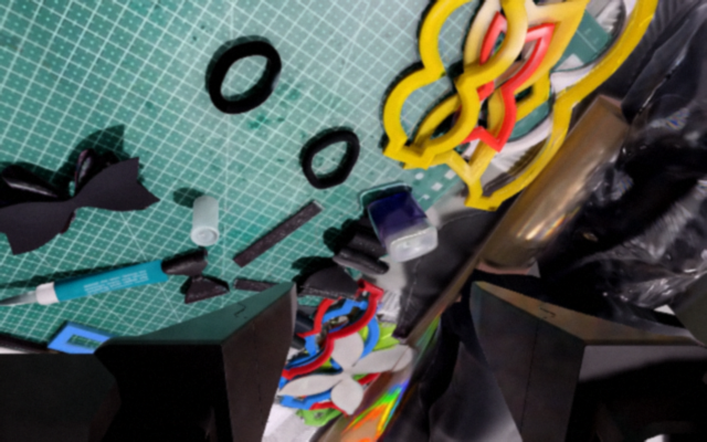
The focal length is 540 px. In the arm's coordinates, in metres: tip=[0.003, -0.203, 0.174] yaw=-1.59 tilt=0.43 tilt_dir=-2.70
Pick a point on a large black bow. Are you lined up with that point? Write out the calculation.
Large black bow: at (33, 197)
Where the gripper would land: (315, 60)
Offset right in the picture ≈ -0.166 m
Offset up in the picture ≈ -0.059 m
Picture right, in the arm's axes = (cos(yaw), sin(yaw)) = (cos(-1.59), sin(-1.59)) = (-0.019, -1.000)
Picture up, in the arm's axes = (-sin(yaw), cos(yaw)) = (1.000, -0.019)
Move = offset right · picture right + offset up · picture up = -0.166 · (-0.019, -1.000) + (-0.059) · (1.000, -0.019) = (-0.056, 0.167) m
New position = tip + move = (0.003, -0.203) + (-0.056, 0.167) = (-0.053, -0.036) m
Length of the move = √((-0.056)² + 0.167²) = 0.176 m
Lined up (within 0.02 m)? 0.176 ≥ 0.02, so no
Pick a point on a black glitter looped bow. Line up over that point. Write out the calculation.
Black glitter looped bow: at (365, 246)
Where the gripper would land: (315, 60)
Offset right in the picture ≈ 0.028 m
Offset up in the picture ≈ -0.144 m
Picture right, in the arm's axes = (cos(yaw), sin(yaw)) = (cos(-1.59), sin(-1.59)) = (-0.019, -1.000)
Picture up, in the arm's axes = (-sin(yaw), cos(yaw)) = (1.000, -0.019)
Move = offset right · picture right + offset up · picture up = 0.028 · (-0.019, -1.000) + (-0.144) · (1.000, -0.019) = (-0.145, -0.025) m
New position = tip + move = (0.003, -0.203) + (-0.145, -0.025) = (-0.142, -0.228) m
Length of the move = √((-0.145)² + (-0.025)²) = 0.147 m
Lined up before the move (within 0.02 m)? 0.147 ≥ 0.02, so no
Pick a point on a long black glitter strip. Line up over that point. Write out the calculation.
Long black glitter strip: at (254, 253)
Where the gripper would land: (315, 60)
Offset right in the picture ≈ -0.051 m
Offset up in the picture ≈ -0.146 m
Picture right, in the arm's axes = (cos(yaw), sin(yaw)) = (cos(-1.59), sin(-1.59)) = (-0.019, -1.000)
Picture up, in the arm's axes = (-sin(yaw), cos(yaw)) = (1.000, -0.019)
Move = offset right · picture right + offset up · picture up = -0.051 · (-0.019, -1.000) + (-0.146) · (1.000, -0.019) = (-0.145, 0.054) m
New position = tip + move = (0.003, -0.203) + (-0.145, 0.054) = (-0.142, -0.149) m
Length of the move = √((-0.145)² + 0.054²) = 0.155 m
Lined up before the move (within 0.02 m)? 0.155 ≥ 0.02, so no
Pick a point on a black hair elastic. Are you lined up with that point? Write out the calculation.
Black hair elastic: at (231, 108)
Where the gripper would land: (315, 60)
Offset right in the picture ≈ -0.049 m
Offset up in the picture ≈ -0.019 m
Picture right, in the arm's axes = (cos(yaw), sin(yaw)) = (cos(-1.59), sin(-1.59)) = (-0.019, -1.000)
Picture up, in the arm's axes = (-sin(yaw), cos(yaw)) = (1.000, -0.019)
Move = offset right · picture right + offset up · picture up = -0.049 · (-0.019, -1.000) + (-0.019) · (1.000, -0.019) = (-0.018, 0.049) m
New position = tip + move = (0.003, -0.203) + (-0.018, 0.049) = (-0.015, -0.154) m
Length of the move = √((-0.018)² + 0.049²) = 0.052 m
Lined up (within 0.02 m)? 0.052 ≥ 0.02, so no
